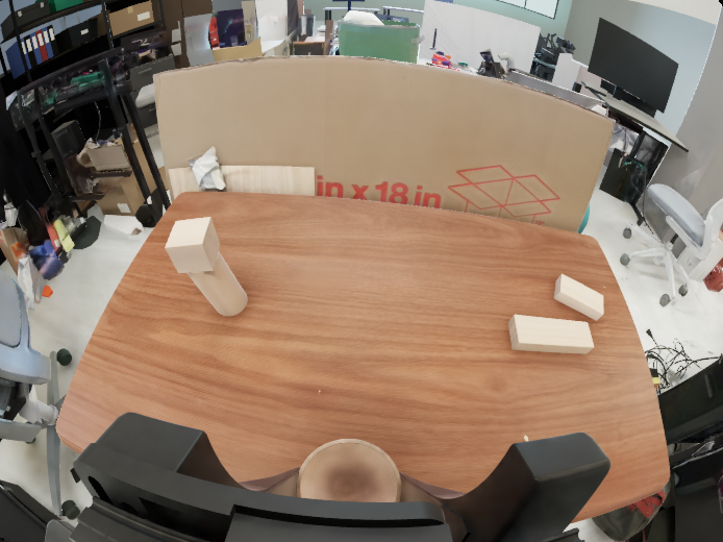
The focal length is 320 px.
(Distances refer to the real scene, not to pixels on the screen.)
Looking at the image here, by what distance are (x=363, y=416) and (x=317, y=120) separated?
31.0cm

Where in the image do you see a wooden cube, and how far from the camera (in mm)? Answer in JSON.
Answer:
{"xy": [197, 243], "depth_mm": 193}

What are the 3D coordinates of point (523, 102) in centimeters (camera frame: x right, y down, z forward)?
(18.7, -19.4, 29.6)

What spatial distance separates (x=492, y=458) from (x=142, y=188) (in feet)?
4.604

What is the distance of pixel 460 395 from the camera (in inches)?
8.87

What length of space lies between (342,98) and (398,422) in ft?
1.068

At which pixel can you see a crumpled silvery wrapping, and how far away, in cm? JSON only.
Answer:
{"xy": [203, 175], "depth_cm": 37.1}

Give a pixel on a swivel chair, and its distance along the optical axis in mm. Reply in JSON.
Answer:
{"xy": [688, 232], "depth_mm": 1011}

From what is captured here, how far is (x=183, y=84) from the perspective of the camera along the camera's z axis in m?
0.306

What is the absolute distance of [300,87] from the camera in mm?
311

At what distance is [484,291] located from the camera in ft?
0.964

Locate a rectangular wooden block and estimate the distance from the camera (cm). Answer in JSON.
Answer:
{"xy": [566, 342], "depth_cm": 24.1}

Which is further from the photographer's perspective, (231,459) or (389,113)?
(389,113)

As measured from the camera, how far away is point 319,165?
0.369 m

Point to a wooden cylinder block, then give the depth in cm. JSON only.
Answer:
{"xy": [226, 297], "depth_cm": 24.3}

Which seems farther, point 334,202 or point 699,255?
point 699,255

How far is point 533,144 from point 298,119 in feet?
0.930

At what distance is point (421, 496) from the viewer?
0.088m

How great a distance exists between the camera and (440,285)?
296 millimetres

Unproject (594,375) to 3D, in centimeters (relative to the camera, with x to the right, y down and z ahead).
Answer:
(22.4, 9.9, 23.4)

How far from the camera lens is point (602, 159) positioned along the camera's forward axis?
0.316 meters

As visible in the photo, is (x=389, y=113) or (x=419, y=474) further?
(x=389, y=113)
